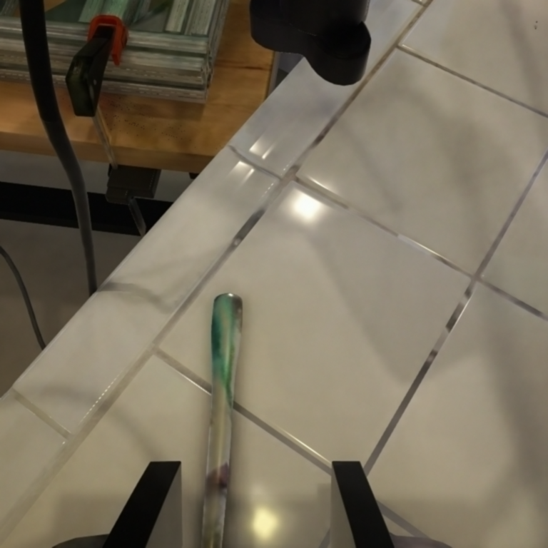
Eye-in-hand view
depth of the metal utensil @ (224, 307)
In centimetres, please. Round it. Use a full sentence.

The camera is separated from the metal utensil @ (224, 307) by 24 cm.

Which one's further back, the spot at (123, 332) or the spot at (54, 293)? Use a full sentence.

For the spot at (123, 332) versus the spot at (54, 293), the deeper object is the spot at (54, 293).

The spot at (472, 259) — depth? In centimetres, please. Round it. Use a full sentence.

The camera sees the spot at (472, 259) at a depth of 26 cm.

Is the spot at (166, 192) further away from the camera than the spot at (357, 384)? Yes or no?

yes

What distance is there between the spot at (234, 83) and the metal utensil @ (224, 307)? In centimetres, please. Round it. Use a full sentence.

The spot at (234, 83) and the metal utensil @ (224, 307) are 29 cm apart.

Compute the depth of the spot at (234, 83) in camera coordinates. In centimetres, please. Round it. Use a full sentence.

The spot at (234, 83) sits 47 cm from the camera.

Depth to the spot at (233, 95), please. In centimetres, please. Round it. Use a full sentence.

In this image, the depth of the spot at (233, 95) is roughly 46 cm.

